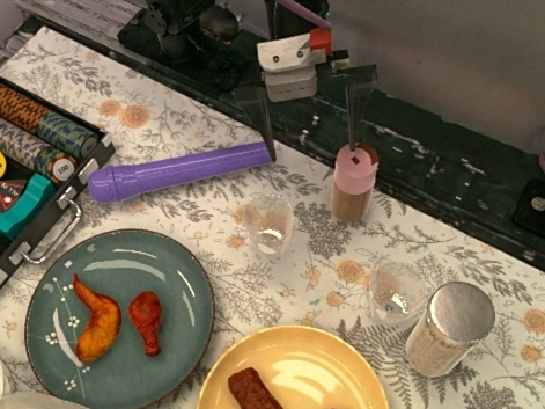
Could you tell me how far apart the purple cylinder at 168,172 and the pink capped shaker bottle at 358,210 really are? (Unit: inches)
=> About 9.5 in.
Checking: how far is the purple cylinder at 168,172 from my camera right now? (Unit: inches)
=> About 30.0 in.
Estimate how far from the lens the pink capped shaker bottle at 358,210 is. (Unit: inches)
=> About 28.6 in.
